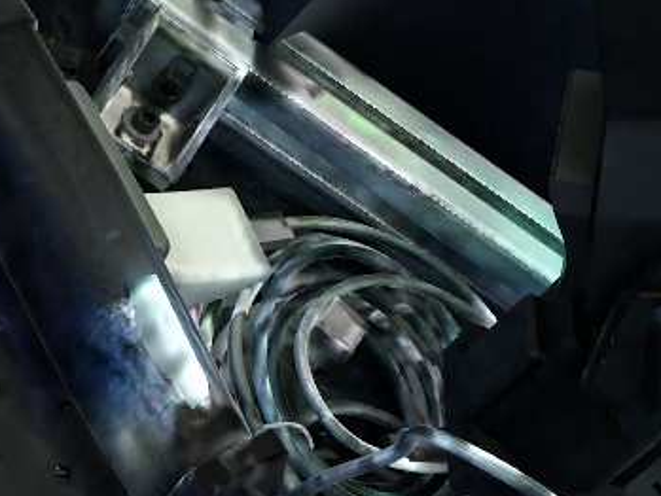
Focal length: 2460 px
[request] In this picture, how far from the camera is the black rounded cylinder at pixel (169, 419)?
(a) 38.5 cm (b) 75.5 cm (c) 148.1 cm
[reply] b
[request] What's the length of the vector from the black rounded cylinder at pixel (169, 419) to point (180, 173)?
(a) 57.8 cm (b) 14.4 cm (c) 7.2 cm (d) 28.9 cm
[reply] b
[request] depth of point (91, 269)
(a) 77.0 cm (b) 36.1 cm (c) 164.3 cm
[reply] a
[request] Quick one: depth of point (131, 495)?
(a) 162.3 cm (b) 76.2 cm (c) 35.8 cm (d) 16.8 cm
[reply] b
